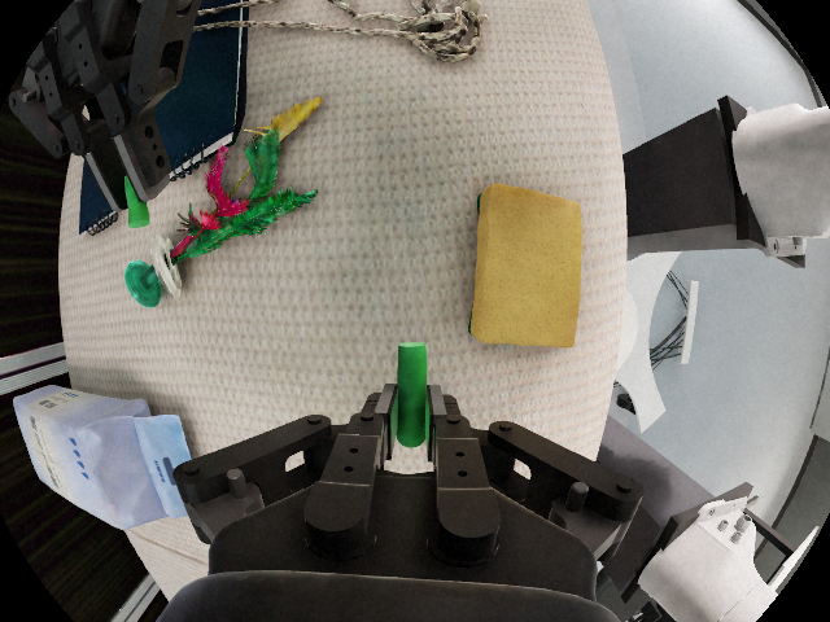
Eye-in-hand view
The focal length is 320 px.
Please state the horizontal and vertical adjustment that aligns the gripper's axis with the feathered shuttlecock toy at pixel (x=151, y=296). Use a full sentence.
The sideways and vertical offset from the gripper's axis to the feathered shuttlecock toy at pixel (x=151, y=296) is 7.9 inches to the left and 2.1 inches up.

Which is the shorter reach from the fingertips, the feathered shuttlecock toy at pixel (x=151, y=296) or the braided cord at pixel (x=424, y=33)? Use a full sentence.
Between the feathered shuttlecock toy at pixel (x=151, y=296) and the braided cord at pixel (x=424, y=33), my fingertips are closest to the feathered shuttlecock toy.

